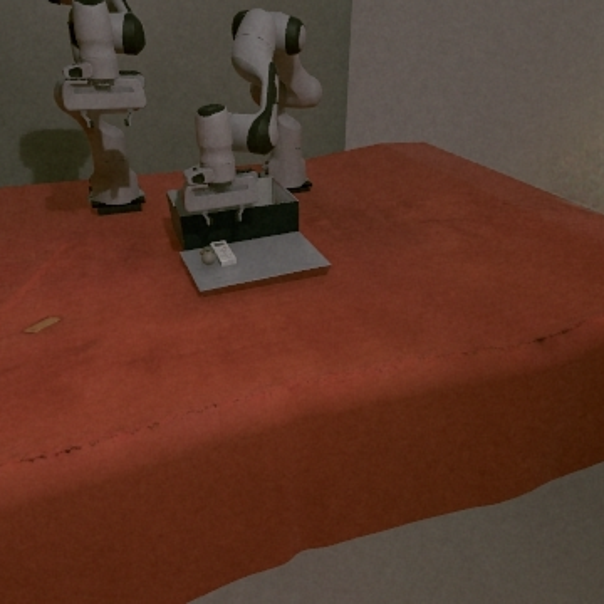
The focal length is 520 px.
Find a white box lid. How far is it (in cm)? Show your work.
Pixel: (252, 269)
Edge pixels: (191, 274), (318, 251)
Size in the image = √((318 - 191)² + (274 - 251)²) = 129 px
Actual size ≈ 34.8 cm
Depth = focal length · actual size / size in the image = 520 · 34.8 / 129 = 140.3 cm
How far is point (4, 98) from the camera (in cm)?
257.8
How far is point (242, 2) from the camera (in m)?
2.812
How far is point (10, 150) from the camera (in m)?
2.692
